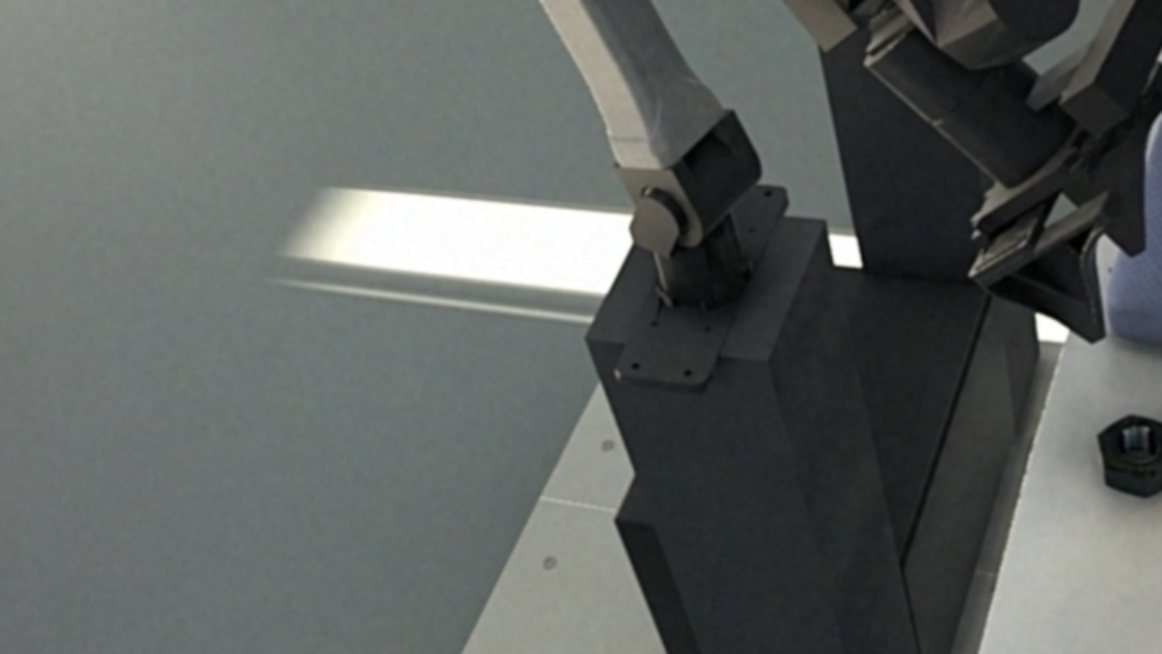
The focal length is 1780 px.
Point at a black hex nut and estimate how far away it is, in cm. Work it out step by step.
Position in the image: (1155, 430)
Opposite edges: (1130, 414), (1147, 498)
Apparent size = √((1147 - 1130)² + (498 - 414)²) = 86 px
Physical size ≈ 5.5 cm
Depth = focal length × physical size / apparent size = 1780 × 5.5 / 86 = 113.8 cm
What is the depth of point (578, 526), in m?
2.09
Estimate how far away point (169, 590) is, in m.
2.18
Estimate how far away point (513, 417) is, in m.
2.24
